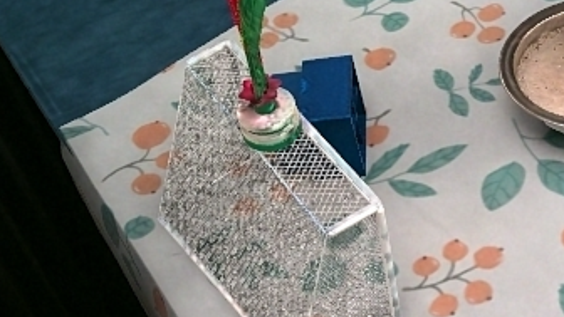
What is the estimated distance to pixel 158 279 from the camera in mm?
853

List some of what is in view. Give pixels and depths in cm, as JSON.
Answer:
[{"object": "white mesh rack", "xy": [348, 222], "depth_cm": 69.6}, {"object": "colourful feather toy", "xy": [259, 119], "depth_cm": 74.1}]

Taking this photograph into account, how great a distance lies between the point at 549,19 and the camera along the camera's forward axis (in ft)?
2.929

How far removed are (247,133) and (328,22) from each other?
273 mm

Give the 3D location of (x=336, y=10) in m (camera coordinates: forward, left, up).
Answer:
(1.005, -0.045, 0.121)

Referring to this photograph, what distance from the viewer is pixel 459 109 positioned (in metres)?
0.903

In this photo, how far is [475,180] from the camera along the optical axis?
854 mm

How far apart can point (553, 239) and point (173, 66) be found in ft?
1.164

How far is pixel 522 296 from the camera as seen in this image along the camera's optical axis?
2.561 ft

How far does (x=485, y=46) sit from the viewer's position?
3.089 ft

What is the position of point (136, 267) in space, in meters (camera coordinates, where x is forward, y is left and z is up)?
(0.884, 0.104, -0.078)

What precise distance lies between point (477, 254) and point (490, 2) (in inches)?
9.91

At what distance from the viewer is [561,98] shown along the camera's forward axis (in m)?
0.852

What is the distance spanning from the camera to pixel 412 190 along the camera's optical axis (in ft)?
2.825

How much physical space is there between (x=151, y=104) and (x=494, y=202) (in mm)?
293
